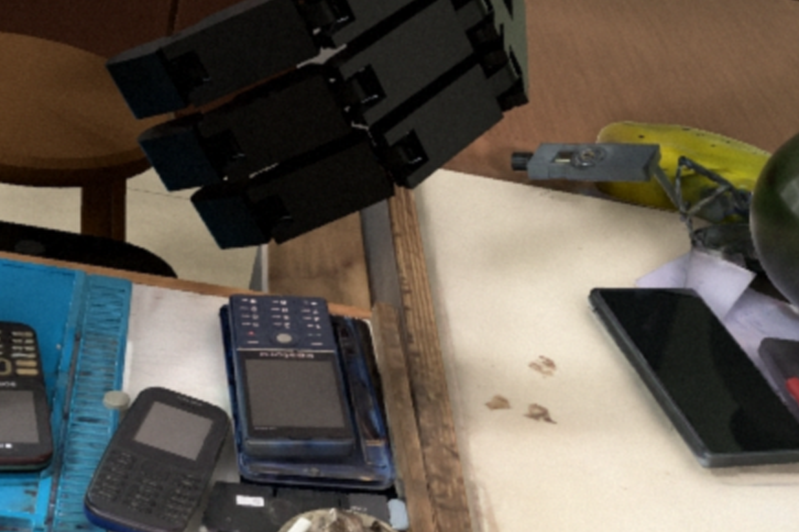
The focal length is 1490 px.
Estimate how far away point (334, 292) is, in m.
0.919
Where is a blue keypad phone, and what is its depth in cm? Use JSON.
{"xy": [292, 393], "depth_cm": 74.1}
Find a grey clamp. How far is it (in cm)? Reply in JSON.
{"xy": [620, 155], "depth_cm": 101.5}
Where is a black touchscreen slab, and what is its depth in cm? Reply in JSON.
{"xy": [673, 345], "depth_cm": 89.7}
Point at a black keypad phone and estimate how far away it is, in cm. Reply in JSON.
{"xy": [13, 408], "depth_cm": 67.6}
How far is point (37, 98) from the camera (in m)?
1.652
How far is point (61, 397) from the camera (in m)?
0.708
